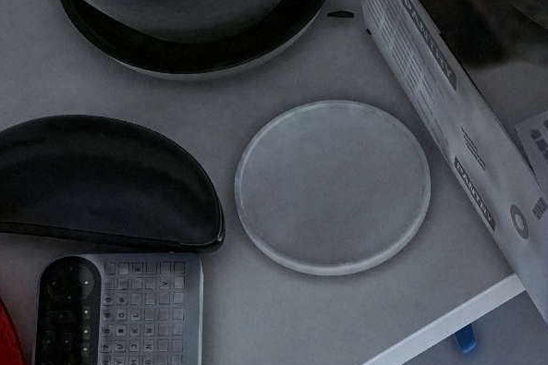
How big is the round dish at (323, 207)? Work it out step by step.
Actual size ≈ 11.5 cm
Opposite edges: (234, 187), (430, 187)
Apparent size = 430 - 234 = 196 px
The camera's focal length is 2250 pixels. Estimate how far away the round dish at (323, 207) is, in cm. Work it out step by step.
Distance = focal length * actual size / apparent size = 2250 * 11.5 / 196 = 132.0 cm
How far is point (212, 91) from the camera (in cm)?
137.2
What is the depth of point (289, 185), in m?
1.319
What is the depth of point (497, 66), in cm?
124.5
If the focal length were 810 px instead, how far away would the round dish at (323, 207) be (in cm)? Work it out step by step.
Distance = focal length * actual size / apparent size = 810 * 11.5 / 196 = 47.5 cm
